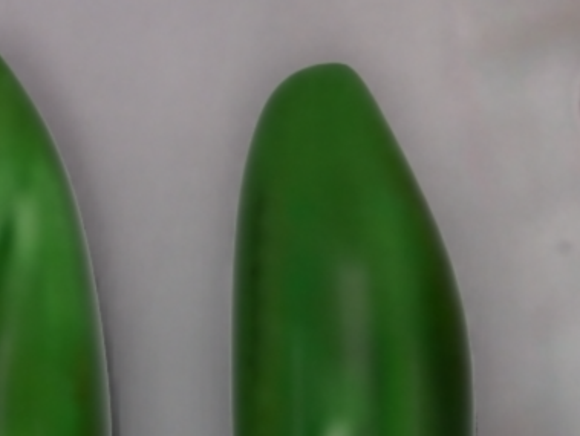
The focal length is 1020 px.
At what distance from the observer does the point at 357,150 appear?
0.191 m

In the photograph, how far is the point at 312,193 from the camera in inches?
7.34

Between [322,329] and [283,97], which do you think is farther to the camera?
[283,97]

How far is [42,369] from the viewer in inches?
6.96

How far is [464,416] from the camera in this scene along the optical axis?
0.178 m

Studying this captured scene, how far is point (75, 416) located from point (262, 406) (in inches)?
1.29

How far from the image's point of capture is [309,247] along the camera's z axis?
0.595 feet

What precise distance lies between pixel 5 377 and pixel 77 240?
3.2 cm

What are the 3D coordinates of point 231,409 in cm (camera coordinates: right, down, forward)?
(-1.0, 3.5, 18.5)

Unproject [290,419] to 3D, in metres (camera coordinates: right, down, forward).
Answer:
(0.000, 0.034, 0.173)

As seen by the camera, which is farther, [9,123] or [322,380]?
[9,123]

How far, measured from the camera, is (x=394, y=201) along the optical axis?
0.187 metres

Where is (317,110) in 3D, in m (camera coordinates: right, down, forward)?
(0.005, -0.021, 0.197)

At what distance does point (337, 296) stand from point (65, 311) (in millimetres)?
49

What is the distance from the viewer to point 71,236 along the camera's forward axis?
0.194m

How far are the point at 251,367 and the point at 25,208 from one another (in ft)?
0.170

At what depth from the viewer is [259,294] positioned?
0.182m

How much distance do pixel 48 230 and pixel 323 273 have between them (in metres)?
0.052

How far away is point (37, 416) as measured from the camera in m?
0.174

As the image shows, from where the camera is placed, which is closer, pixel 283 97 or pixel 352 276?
pixel 352 276
